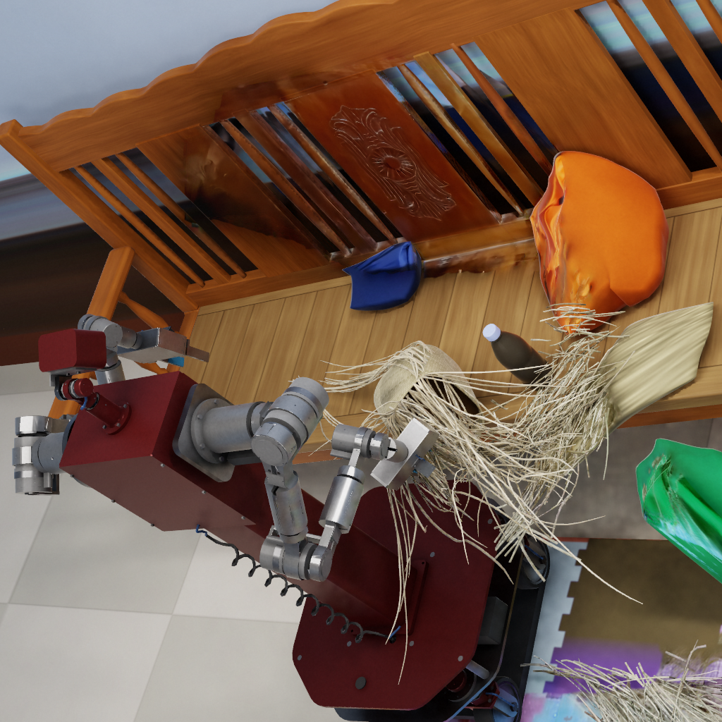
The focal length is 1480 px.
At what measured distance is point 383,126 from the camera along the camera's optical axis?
327.4cm

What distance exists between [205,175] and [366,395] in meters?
0.67

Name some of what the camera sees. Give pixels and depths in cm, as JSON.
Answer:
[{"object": "blue cloth bag", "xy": [385, 284], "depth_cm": 358.9}]

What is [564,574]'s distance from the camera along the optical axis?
11.234 feet

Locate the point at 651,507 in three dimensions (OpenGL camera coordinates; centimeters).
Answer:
(58.5, -29.4, -297.4)

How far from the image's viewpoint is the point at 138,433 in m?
2.67

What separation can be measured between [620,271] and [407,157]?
0.59 metres

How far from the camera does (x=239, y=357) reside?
391.2 centimetres

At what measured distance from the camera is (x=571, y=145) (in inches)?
123.72

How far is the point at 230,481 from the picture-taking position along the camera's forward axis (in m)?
2.76

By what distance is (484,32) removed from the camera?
294.6 cm

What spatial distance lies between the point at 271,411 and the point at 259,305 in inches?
57.45

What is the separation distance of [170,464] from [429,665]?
0.81 metres

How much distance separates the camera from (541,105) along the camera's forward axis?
3.07 meters

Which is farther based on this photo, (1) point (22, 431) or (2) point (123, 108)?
(2) point (123, 108)

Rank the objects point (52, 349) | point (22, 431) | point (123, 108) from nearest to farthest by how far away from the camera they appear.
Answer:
point (52, 349)
point (22, 431)
point (123, 108)

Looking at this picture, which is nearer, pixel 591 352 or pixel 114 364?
pixel 591 352

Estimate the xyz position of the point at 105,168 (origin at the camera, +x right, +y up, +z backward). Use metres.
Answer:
(-0.646, 0.487, -3.734)
